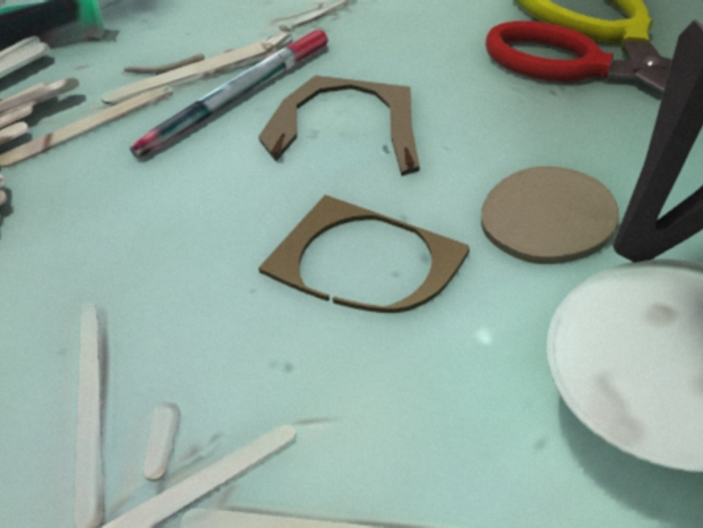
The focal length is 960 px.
Seen from the camera, of the point at [616, 325] and the curved brown cardboard offcut at [286, 115] the further one is the curved brown cardboard offcut at [286, 115].
Checking the brown round disc at [512, 223] against the marker at [172, 124], the one with less depth is the brown round disc.
Between the point at [674, 86] and the scissors at [562, 36], the distance is 18.5 centimetres.
In the depth comparison of the craft stick at [236, 462] and the scissors at [562, 36], the closer one is the craft stick.
The distance from the camera to the point at [422, 301] is 36.5 centimetres.
